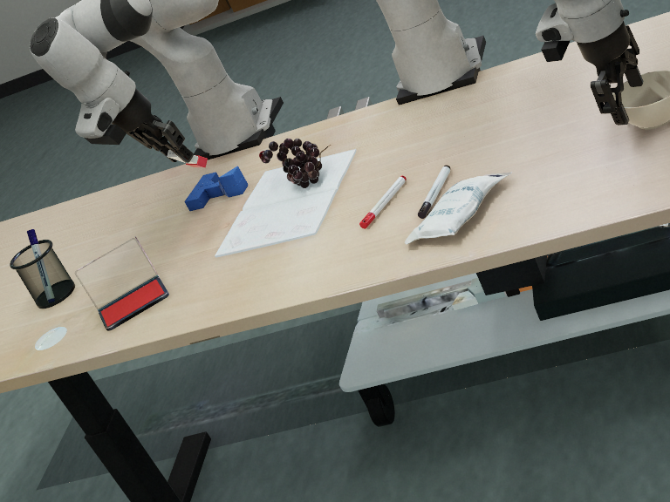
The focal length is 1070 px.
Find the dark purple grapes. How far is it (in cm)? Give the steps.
Pixel: (302, 179)
Edge pixels: (292, 182), (306, 141)
Span in the image = √((306 - 292)² + (182 - 141)²) = 43 px
True span ≈ 8.7 cm
Distance from the camera = focal length × true span / span in the image = 1070 × 8.7 / 43 = 216.5 cm
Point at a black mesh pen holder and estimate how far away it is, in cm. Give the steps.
Pixel: (51, 288)
Edge pixels: (26, 246), (59, 302)
Span in the image = √((59 - 26)² + (302 - 246)²) = 65 px
True span ≈ 13.2 cm
Distance from the camera = focal length × true span / span in the image = 1070 × 13.2 / 65 = 217.3 cm
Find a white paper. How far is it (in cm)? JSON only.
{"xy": [289, 201], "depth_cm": 201.8}
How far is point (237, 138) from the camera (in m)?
2.334
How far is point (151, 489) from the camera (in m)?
2.453
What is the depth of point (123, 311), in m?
1.905
